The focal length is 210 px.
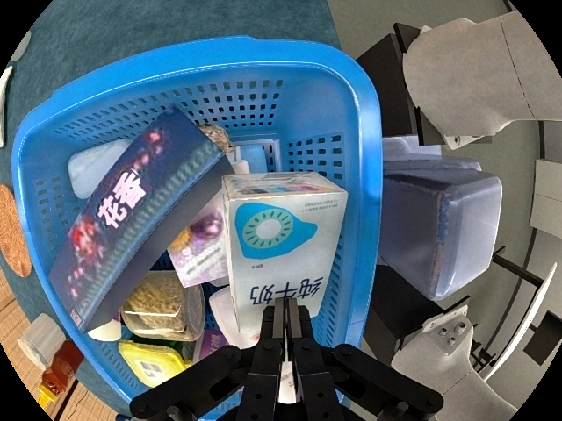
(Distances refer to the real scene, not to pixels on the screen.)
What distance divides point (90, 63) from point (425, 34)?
41.7 centimetres

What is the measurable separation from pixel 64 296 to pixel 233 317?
14.3 centimetres

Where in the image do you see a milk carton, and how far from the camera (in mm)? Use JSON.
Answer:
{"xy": [286, 242], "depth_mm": 111}

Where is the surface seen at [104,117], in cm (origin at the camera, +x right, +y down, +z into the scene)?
(-11.7, -6.1, 9.8)

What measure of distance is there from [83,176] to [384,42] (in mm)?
367

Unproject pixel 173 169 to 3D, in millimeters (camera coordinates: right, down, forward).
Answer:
(-59, -22, 105)

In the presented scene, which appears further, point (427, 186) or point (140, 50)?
point (427, 186)

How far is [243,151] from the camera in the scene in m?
0.177

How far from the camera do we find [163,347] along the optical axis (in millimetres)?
156

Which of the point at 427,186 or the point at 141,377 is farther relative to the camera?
the point at 427,186

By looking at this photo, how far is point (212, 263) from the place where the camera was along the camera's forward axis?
6.29 inches

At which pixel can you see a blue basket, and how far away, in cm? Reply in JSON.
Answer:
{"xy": [328, 77], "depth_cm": 9.4}

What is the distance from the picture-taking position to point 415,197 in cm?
29.0

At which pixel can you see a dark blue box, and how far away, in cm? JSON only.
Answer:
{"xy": [179, 162], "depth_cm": 10.6}

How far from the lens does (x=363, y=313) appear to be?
130mm

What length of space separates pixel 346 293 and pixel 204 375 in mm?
100

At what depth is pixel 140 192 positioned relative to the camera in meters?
0.103

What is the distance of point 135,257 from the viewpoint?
0.332ft

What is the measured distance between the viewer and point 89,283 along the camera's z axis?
0.094m

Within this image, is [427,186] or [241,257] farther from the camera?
[427,186]
